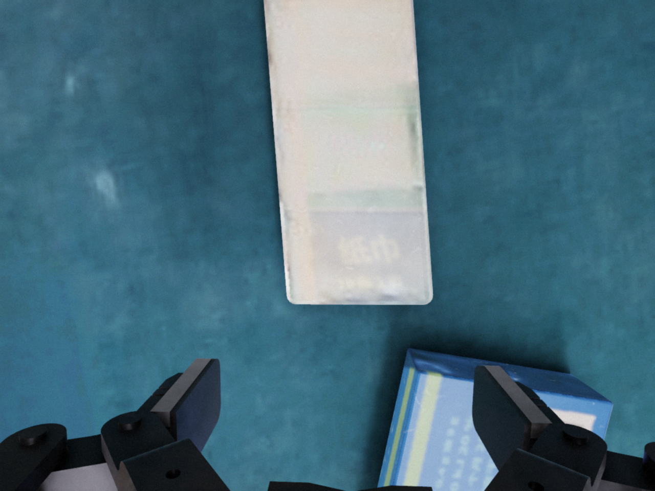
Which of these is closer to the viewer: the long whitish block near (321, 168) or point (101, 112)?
The long whitish block near (321, 168).
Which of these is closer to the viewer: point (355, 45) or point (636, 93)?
Point (355, 45).
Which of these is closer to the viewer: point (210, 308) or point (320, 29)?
Point (320, 29).
